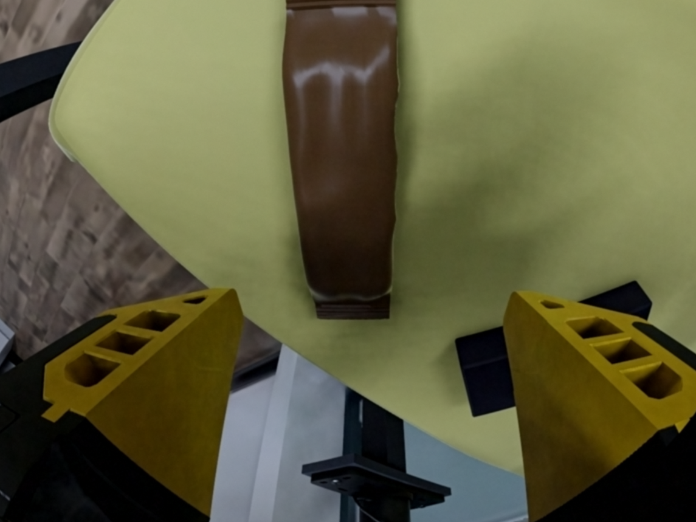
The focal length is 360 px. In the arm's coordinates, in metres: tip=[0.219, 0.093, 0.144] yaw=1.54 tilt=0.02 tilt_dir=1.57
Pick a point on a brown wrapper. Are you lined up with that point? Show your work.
Brown wrapper: at (324, 158)
Spot straight below the gripper: (370, 205)
Offset right in the picture ~ -0.018 m
Offset up in the picture ~ 0.020 m
Picture right, in the arm's axes = (cos(yaw), sin(yaw)) = (cos(1.54), sin(1.54)) = (0.031, 1.000)
Picture up, in the arm's axes = (-sin(yaw), cos(yaw)) = (-1.000, 0.031)
Move = offset right * picture right + offset up * picture up = -0.018 * (0.031, 1.000) + 0.020 * (-1.000, 0.031) = (-0.021, -0.017) m
New position = tip + move = (0.219, 0.093) + (-0.021, -0.017) = (0.198, 0.076) m
Distance to move = sqrt((-0.021)**2 + (-0.017)**2) = 0.027 m
Lined up (within 0.02 m)? 0.027 >= 0.02, so no
